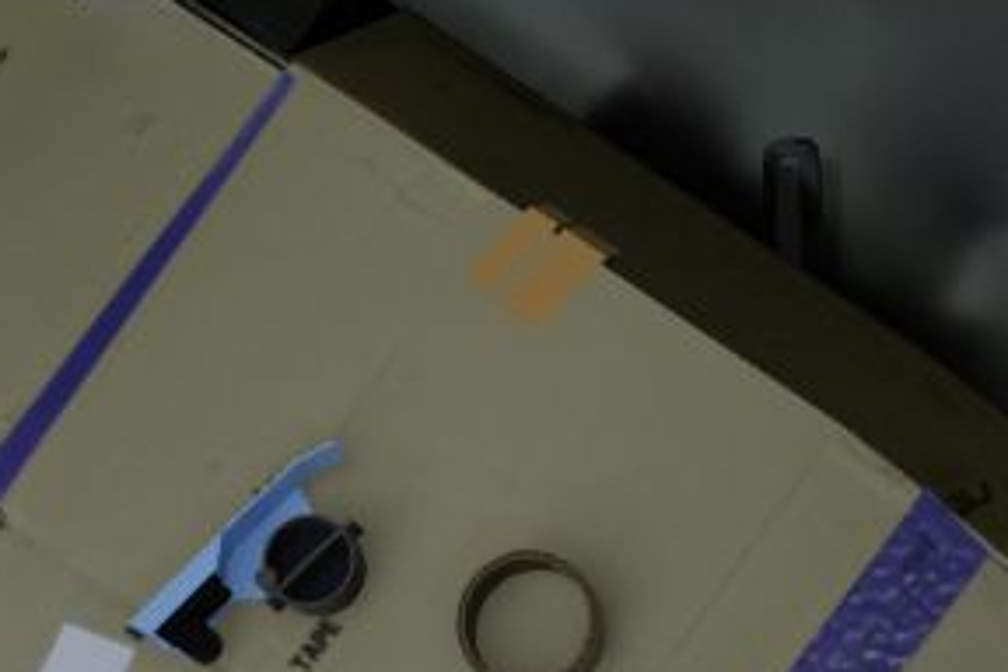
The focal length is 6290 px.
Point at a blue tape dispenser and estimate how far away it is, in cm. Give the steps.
Pixel: (323, 561)
Edge pixels: (223, 528), (305, 615)
Size in pixels = √((305 - 223)² + (615 - 528)²) = 120 px
True size ≈ 8.4 cm
Distance = focal length × true size / size in pixels = 6290 × 8.4 / 120 = 440.3 cm
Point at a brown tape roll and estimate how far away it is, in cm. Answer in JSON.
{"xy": [523, 558], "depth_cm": 436.8}
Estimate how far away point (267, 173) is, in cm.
450.6
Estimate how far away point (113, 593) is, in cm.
444.8
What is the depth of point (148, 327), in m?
4.490
